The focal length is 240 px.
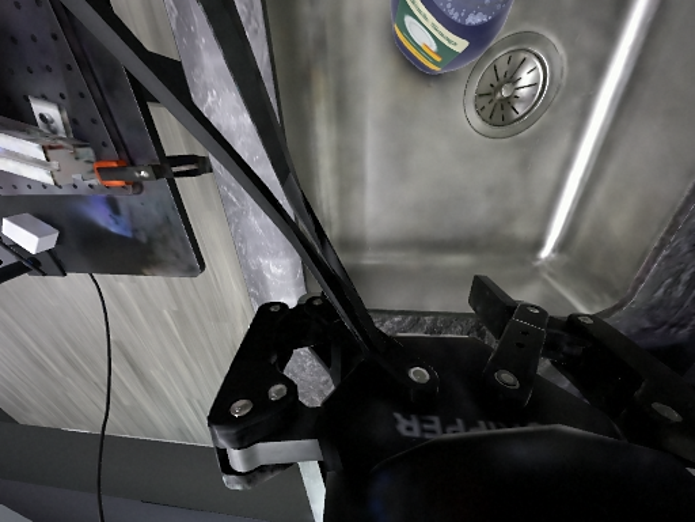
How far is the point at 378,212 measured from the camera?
0.417 meters

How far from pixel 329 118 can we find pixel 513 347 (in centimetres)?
37.2

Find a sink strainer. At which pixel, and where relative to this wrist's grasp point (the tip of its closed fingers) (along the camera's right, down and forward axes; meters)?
(505, 84), offset (0.173, -0.246, 0.152)

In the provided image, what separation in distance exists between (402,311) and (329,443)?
29.3 centimetres

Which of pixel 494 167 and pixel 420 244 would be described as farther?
pixel 420 244

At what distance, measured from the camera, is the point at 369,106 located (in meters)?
0.345

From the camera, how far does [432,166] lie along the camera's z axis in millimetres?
374

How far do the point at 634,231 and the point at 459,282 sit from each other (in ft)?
0.669

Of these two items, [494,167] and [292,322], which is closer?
[292,322]

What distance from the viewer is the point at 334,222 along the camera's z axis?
430mm

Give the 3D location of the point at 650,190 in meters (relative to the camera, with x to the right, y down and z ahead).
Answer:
(0.337, -0.078, 0.268)

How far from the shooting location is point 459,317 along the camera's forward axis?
0.326 m

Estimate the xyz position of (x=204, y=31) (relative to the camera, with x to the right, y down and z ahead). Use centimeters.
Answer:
(-12.5, -20.0, 21.1)

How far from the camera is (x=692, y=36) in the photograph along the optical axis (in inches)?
9.18

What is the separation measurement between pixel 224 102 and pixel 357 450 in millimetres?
293

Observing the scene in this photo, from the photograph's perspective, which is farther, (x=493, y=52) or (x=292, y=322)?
(x=493, y=52)

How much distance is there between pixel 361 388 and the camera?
74mm

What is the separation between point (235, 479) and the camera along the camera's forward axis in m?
0.067
